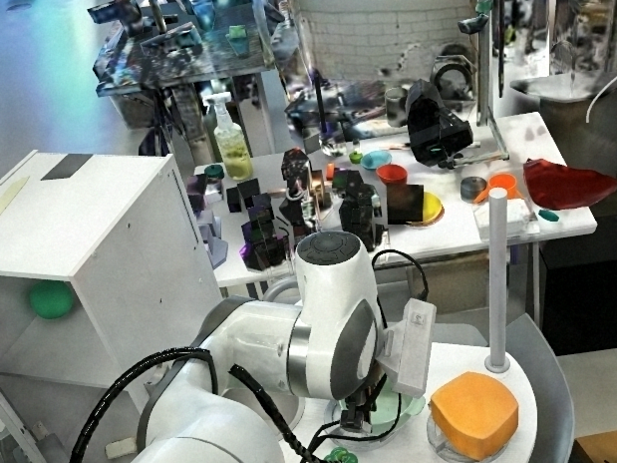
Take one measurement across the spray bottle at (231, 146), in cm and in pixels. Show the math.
Actual size ≈ 28.4 cm
Edge pixels: (215, 93), (242, 179)
Apparent size = √((242 - 215)² + (179 - 93)²) = 90 px
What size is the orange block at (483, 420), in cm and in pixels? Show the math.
Actual size ≈ 12.1 cm
Edge pixels: (452, 380), (502, 446)
Apparent size = √((502 - 452)² + (446 - 380)²) = 83 px
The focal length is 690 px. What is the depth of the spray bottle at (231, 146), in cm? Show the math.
Depth = focal length · actual size / apparent size = 690 · 28.4 / 90 = 217.7 cm
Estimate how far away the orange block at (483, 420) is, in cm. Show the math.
Depth = focal length · actual size / apparent size = 690 · 12.1 / 83 = 100.6 cm
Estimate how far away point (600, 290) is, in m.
2.115
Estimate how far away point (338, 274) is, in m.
0.717
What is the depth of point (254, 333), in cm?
70.6
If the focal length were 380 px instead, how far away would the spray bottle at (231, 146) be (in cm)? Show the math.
Depth = focal length · actual size / apparent size = 380 · 28.4 / 90 = 119.9 cm
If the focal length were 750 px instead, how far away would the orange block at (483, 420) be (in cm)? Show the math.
Depth = focal length · actual size / apparent size = 750 · 12.1 / 83 = 109.3 cm
